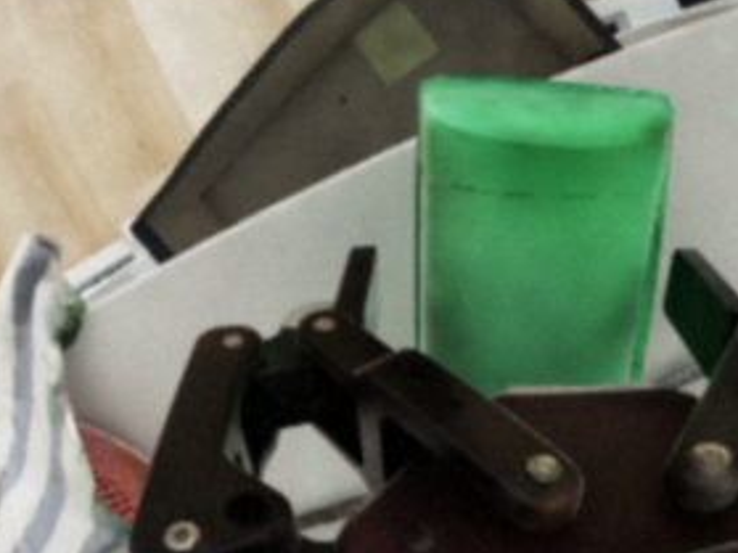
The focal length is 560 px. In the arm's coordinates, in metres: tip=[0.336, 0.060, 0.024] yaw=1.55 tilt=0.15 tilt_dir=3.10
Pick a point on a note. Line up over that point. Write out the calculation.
Note: pixel (387, 41)
Spot straight below the gripper: (501, 213)
Gap right in the picture ≈ -0.063 m
Gap up in the picture ≈ 0.083 m
Picture right, in the arm's axes = (cos(yaw), sin(yaw)) = (cos(1.55), sin(1.55)) = (0.021, 1.000)
Picture up, in the arm's axes = (-sin(yaw), cos(yaw)) = (-1.000, 0.021)
Move = gap right * picture right + gap up * picture up = -0.063 * (0.021, 1.000) + 0.083 * (-1.000, 0.021) = (-0.084, -0.061) m
Goal = tip + move = (0.336, 0.060) + (-0.084, -0.061) = (0.252, -0.001) m
Length of the move = sqrt((-0.084)^2 + (-0.061)^2) = 0.104 m
Lined up to begin with (within 0.02 m)? 0.104 >= 0.02, so no
